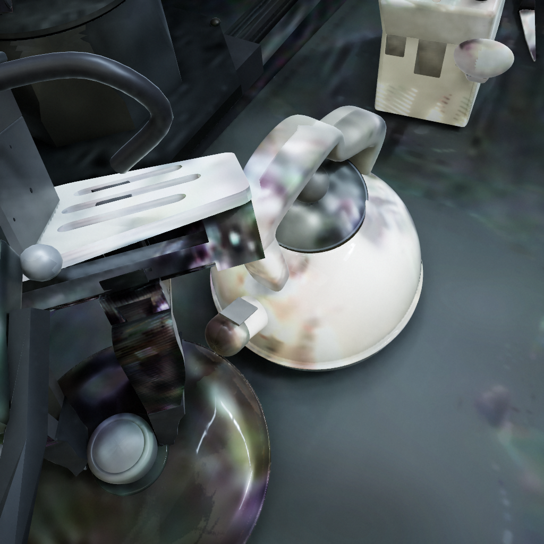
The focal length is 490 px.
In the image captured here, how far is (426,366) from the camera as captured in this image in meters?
0.271

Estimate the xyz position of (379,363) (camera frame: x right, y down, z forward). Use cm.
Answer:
(6.0, 5.1, 27.4)

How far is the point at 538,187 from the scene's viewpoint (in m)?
0.332

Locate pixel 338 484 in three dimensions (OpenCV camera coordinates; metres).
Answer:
(0.033, 0.106, 0.242)

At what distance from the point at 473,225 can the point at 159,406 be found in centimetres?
23.4

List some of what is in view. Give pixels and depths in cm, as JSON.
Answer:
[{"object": "spoon", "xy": [488, 52], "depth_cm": 25.9}, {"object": "utensil", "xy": [529, 19], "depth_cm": 42.5}]

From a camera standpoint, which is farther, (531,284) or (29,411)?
(531,284)

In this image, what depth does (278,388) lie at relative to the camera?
27.1 cm

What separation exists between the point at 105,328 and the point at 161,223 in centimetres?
18.9

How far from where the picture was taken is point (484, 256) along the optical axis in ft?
1.003

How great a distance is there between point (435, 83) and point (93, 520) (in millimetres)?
331

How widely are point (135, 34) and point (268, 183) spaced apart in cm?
17.0

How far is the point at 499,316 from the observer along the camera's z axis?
0.283m

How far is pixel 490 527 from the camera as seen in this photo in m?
0.227

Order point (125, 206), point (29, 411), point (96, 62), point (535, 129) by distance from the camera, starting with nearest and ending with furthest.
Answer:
point (29, 411)
point (96, 62)
point (125, 206)
point (535, 129)

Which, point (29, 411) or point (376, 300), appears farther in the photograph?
point (376, 300)

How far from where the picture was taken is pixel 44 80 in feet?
0.337

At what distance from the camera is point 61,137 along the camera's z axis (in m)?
0.312
